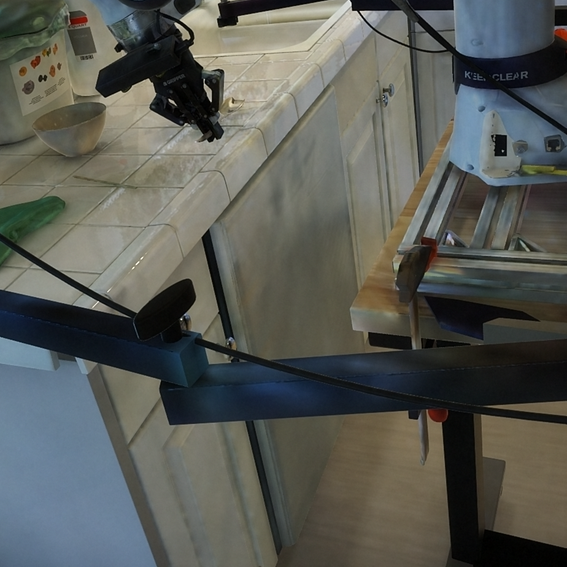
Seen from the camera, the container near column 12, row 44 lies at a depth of 4.1 feet.
